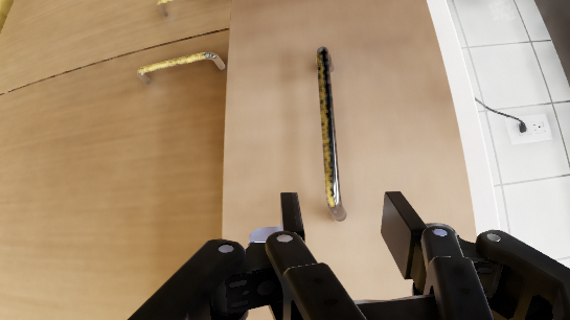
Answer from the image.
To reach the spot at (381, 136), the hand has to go right.
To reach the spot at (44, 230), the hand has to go left.
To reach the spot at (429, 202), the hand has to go right.
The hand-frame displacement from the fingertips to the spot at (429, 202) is 62 mm to the right, 18 mm down and 45 mm forward.
